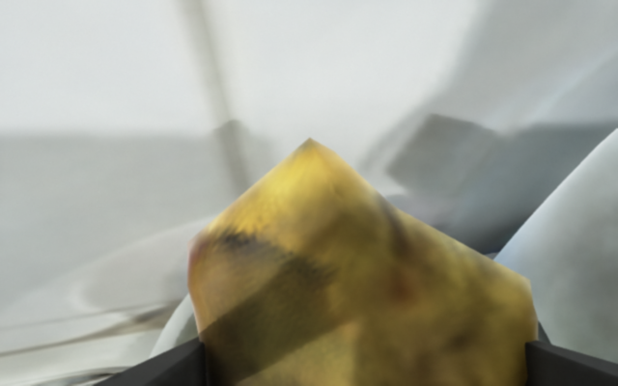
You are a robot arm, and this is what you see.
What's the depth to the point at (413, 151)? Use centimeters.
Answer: 12.5 centimeters, roughly.
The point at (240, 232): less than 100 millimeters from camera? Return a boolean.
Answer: True
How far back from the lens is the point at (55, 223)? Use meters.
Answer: Approximately 0.126 meters.
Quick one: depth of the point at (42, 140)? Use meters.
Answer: The point at (42, 140) sits about 0.095 meters away.
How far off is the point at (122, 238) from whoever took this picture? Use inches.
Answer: 5.6 inches from the camera.
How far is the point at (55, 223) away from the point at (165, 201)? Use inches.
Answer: About 1.4 inches apart.
